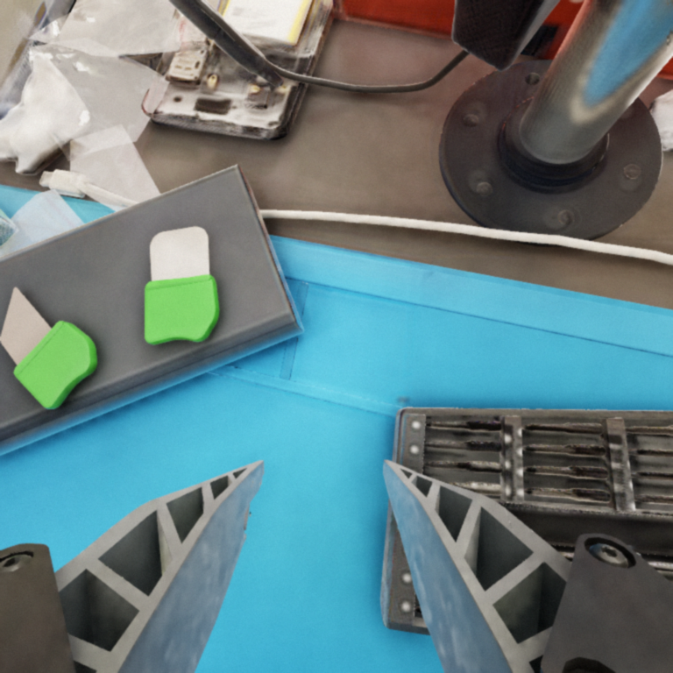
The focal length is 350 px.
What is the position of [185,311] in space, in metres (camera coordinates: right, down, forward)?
(-0.059, -0.010, 0.135)

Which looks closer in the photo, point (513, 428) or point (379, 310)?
point (513, 428)

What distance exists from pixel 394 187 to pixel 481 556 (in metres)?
0.15

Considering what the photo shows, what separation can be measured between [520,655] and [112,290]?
6.51 inches

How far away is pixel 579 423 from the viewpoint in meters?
0.12

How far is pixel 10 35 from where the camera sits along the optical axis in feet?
0.65

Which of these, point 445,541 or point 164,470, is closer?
point 445,541

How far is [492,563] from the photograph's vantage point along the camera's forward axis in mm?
70

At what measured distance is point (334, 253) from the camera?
0.530ft

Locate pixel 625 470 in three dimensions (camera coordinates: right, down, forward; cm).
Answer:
(9.9, 4.6, 12.0)

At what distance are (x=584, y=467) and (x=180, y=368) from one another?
0.15m

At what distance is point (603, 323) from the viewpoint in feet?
0.47

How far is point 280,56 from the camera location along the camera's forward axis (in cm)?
18.4

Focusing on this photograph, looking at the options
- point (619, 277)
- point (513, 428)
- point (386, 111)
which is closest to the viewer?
point (513, 428)

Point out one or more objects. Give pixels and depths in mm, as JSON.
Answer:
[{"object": "clear bag", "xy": [97, 135], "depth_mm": 182}, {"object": "crumpled white wipe", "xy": [18, 140], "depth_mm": 177}, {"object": "white cable", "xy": [268, 213], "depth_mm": 169}]

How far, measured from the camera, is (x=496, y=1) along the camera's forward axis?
9.6 cm

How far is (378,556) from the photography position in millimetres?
138

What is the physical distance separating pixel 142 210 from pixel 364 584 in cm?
18.0
